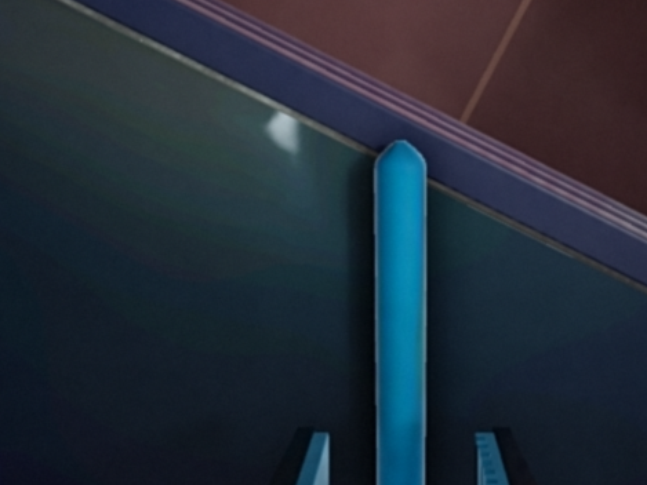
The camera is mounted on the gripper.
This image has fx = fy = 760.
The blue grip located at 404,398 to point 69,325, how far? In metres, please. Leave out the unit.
0.086
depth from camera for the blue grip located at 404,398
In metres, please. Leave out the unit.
0.185
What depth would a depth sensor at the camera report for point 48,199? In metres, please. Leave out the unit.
0.193
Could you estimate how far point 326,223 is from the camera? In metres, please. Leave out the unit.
0.187
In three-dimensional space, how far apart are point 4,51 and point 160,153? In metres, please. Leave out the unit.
0.043
